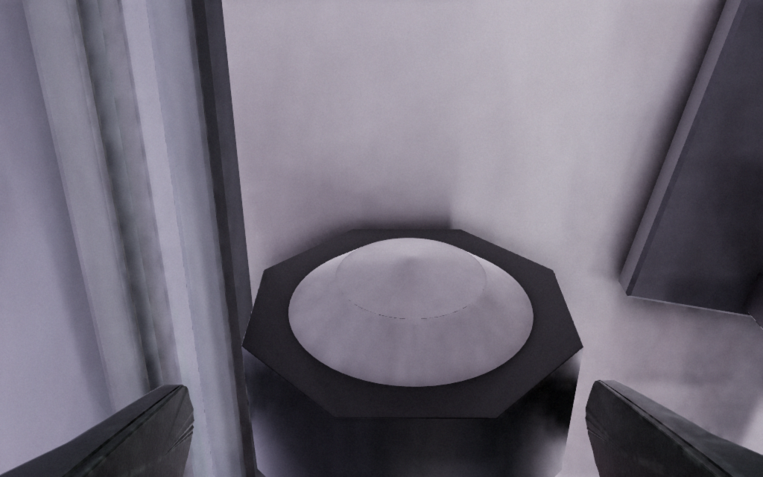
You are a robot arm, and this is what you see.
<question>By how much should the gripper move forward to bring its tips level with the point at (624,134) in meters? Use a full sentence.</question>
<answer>The fingertips would come level with the point at (624,134) after a forward move of 0.049 m.</answer>
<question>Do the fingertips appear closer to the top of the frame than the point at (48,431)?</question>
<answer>Yes.</answer>
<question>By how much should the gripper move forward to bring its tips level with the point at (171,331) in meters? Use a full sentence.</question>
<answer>The fingertips would come level with the point at (171,331) after a forward move of 0.060 m.</answer>
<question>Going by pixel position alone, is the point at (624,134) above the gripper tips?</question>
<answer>Yes.</answer>
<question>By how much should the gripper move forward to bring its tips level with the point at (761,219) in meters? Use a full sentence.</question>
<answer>The fingertips would come level with the point at (761,219) after a forward move of 0.035 m.</answer>
